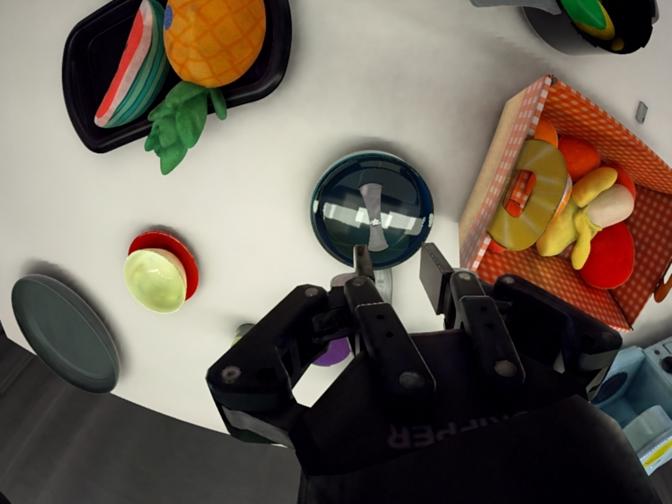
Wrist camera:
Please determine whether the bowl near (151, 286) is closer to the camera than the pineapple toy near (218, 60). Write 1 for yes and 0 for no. 0
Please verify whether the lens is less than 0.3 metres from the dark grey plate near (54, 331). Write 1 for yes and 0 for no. 0
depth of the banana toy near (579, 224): It's 0.248 metres away.
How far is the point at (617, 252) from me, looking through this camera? About 0.251 metres.
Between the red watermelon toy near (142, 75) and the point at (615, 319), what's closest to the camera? It's the red watermelon toy near (142, 75).
